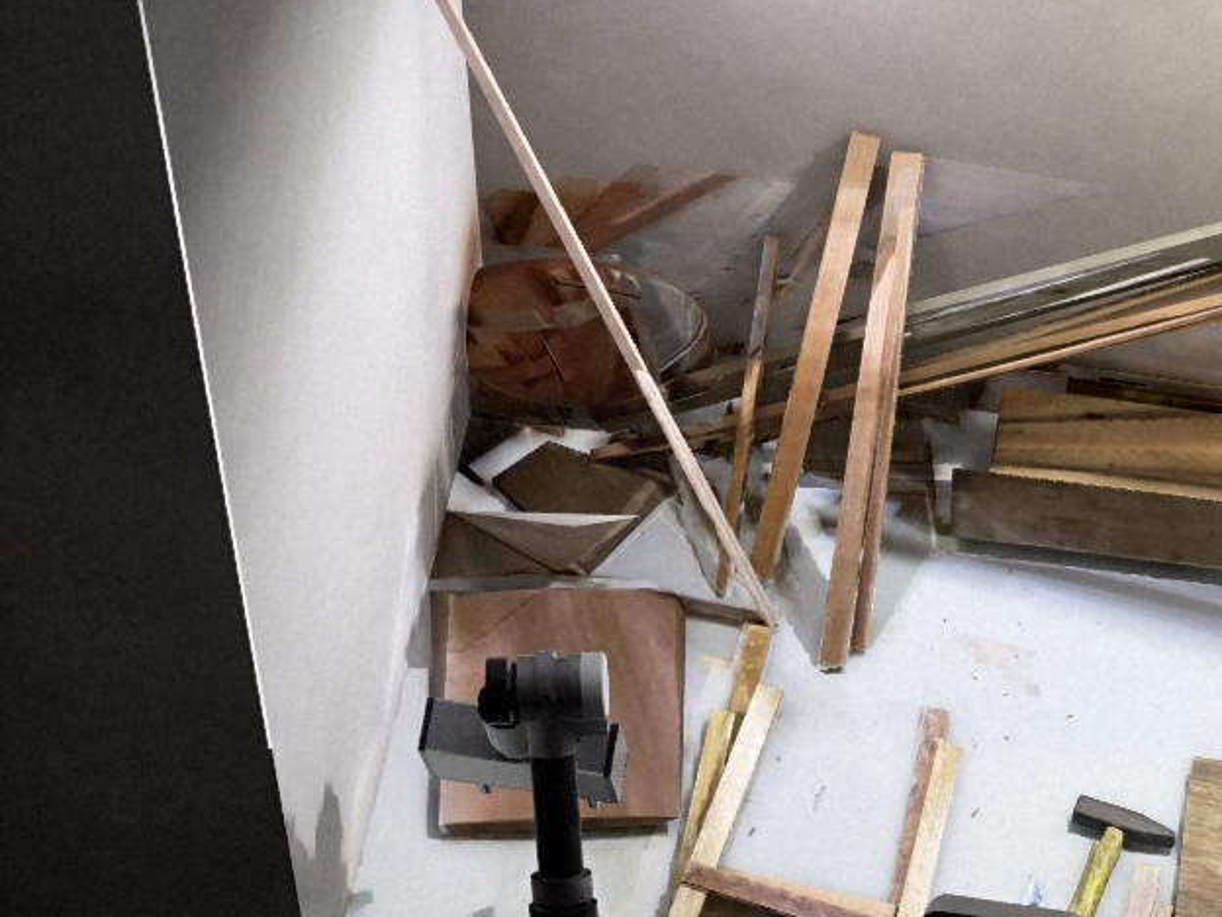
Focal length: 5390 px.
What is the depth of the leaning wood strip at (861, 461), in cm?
468.2
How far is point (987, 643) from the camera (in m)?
4.569
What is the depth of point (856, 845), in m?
4.459
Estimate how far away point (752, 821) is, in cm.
447.4
